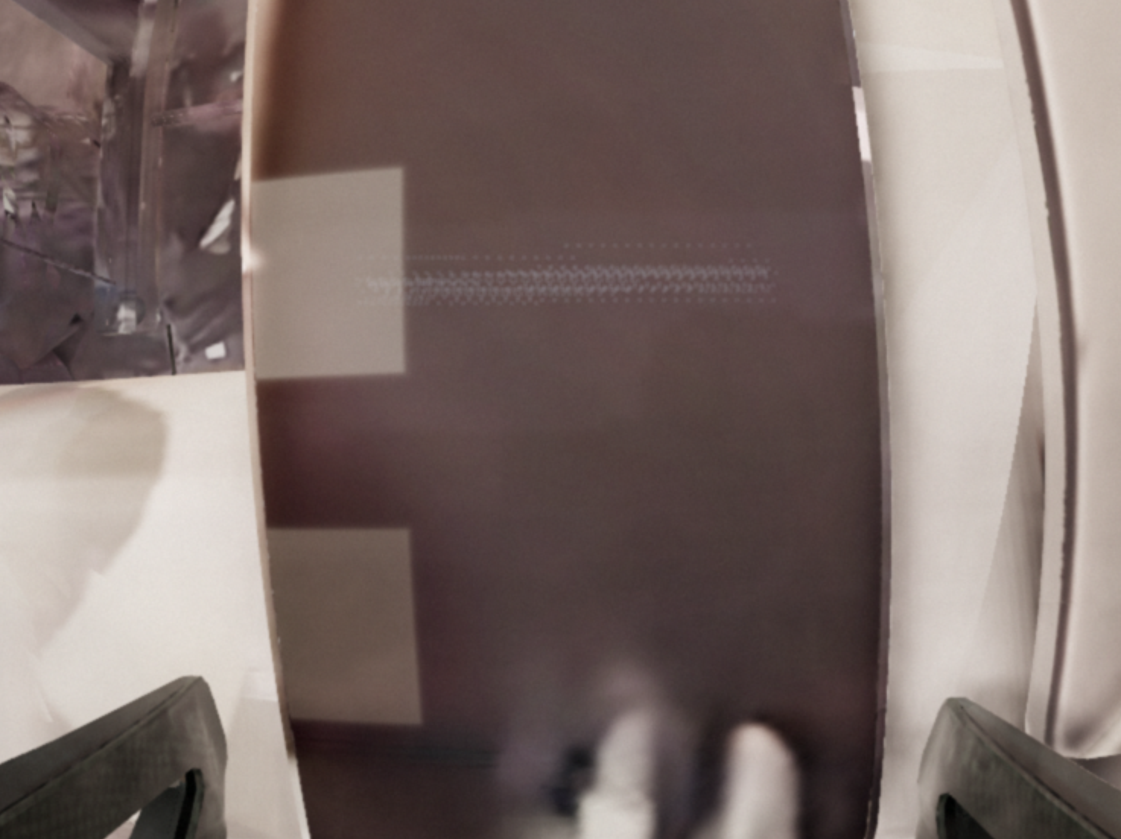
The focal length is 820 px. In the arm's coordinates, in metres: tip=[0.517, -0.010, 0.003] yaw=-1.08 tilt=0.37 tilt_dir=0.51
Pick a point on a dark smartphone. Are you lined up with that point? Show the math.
Dark smartphone: at (452, 248)
Where the gripper would land: (568, 726)
Gap right in the picture ≈ -0.013 m
Gap up in the picture ≈ 0.059 m
Picture right, in the arm's axes = (cos(yaw), sin(yaw)) = (cos(-1.08), sin(-1.08)) = (0.471, -0.882)
Picture up, in the arm's axes = (-sin(yaw), cos(yaw)) = (0.882, 0.471)
Move = gap right × picture right + gap up × picture up = -0.013 × (0.471, -0.882) + 0.059 × (0.882, 0.471) = (0.046, 0.039) m
Goal = tip + move = (0.517, -0.010) + (0.046, 0.039) = (0.563, 0.029) m
Length of the move = √(0.046² + 0.039²) = 0.060 m
Lined up (within 0.02 m)? 0.060 ≥ 0.02, so no
